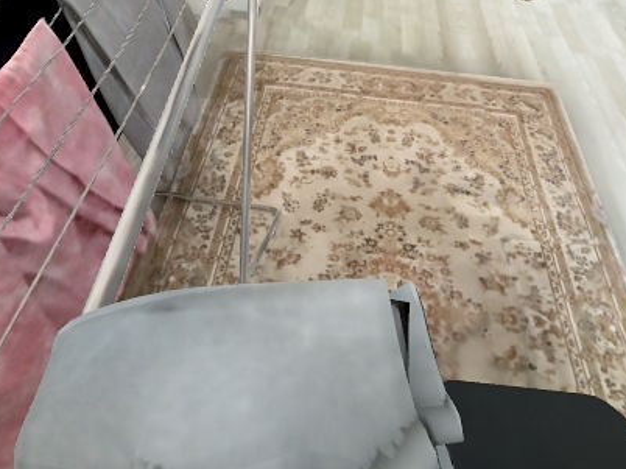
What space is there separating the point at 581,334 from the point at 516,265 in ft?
0.82

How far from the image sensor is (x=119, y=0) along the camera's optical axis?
24.12 inches

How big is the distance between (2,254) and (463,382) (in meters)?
0.72

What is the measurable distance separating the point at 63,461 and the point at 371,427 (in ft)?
0.33

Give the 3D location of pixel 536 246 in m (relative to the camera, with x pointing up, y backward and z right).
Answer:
(-0.044, -1.185, 0.708)

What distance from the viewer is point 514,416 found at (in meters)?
0.64

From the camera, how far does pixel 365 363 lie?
129 millimetres

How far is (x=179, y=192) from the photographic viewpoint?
1.24m

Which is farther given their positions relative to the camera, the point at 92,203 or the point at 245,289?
the point at 92,203

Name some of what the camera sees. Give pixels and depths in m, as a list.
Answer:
- metal drying rack (125, 242): 0.243 m

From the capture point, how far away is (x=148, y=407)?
112mm

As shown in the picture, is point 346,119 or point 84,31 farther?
point 346,119

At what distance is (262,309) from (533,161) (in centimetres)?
154.7

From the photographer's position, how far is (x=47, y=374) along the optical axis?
135mm

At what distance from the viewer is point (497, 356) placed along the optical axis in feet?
3.21

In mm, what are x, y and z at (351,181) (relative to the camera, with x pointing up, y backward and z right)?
(177, -1306, 133)

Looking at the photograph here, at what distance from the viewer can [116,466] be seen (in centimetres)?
10.3

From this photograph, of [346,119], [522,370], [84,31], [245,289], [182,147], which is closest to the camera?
[245,289]
